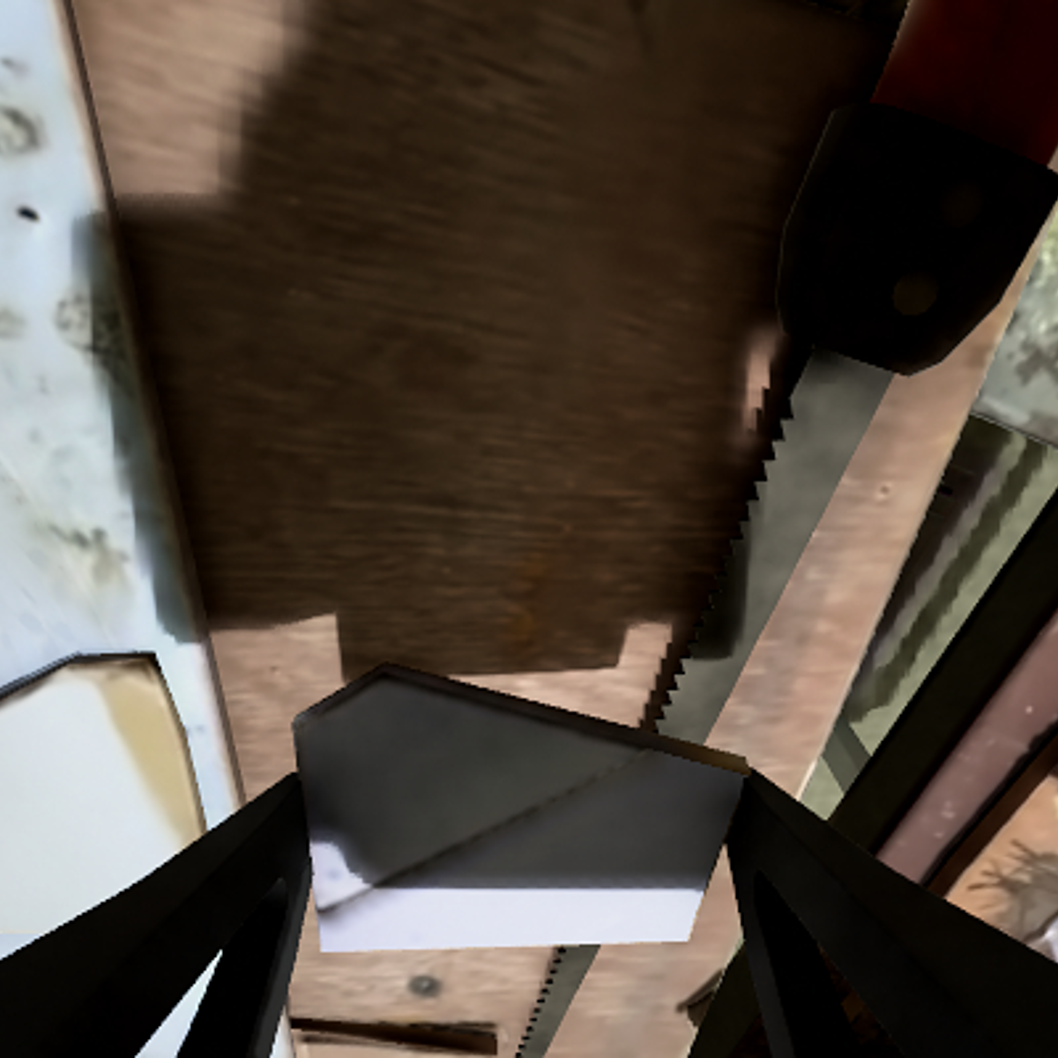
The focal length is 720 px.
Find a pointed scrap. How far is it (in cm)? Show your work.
Pixel: (408, 858)
Edges: (304, 808), (739, 796)
Size in pixels = sqrt((739 - 304)^2 + (808 - 796)^2) = 435 px
True size: about 6.3 cm
Distance = focal length * true size / size in pixels = 720 * 6.3 / 435 = 10.4 cm
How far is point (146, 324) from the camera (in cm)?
12.7
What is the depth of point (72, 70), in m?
0.11
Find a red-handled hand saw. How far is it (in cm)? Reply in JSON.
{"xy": [911, 191], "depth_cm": 10.3}
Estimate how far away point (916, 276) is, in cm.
10.7
